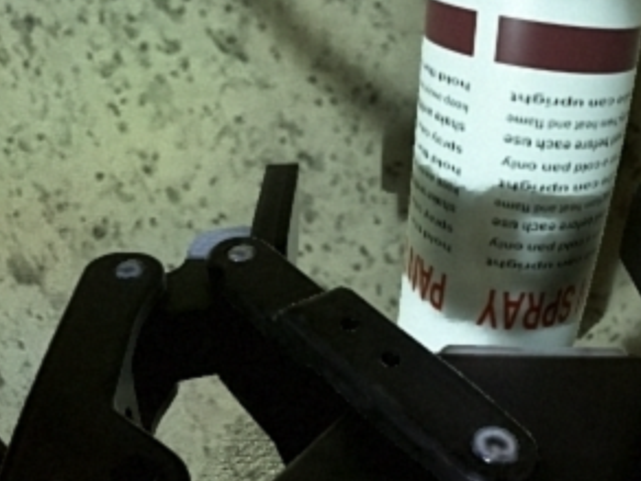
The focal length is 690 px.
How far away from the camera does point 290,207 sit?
0.443 ft

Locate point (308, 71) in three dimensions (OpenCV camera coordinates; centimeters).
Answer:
(-0.3, -4.8, 19.1)

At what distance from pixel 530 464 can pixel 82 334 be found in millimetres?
63

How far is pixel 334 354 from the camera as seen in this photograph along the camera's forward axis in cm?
8.8

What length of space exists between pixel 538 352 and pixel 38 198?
0.173 m

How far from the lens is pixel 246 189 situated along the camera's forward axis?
21.0cm

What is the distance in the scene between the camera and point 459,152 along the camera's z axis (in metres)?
0.153

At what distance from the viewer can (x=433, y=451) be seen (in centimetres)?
7.4

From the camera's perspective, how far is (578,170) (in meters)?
0.147

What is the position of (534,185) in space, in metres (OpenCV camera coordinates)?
(0.047, -0.012, 0.148)

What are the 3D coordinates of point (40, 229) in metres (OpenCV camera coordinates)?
(-0.094, -0.004, 0.220)

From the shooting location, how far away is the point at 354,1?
181 mm

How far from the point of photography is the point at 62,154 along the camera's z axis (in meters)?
0.206

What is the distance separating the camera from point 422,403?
0.262 ft
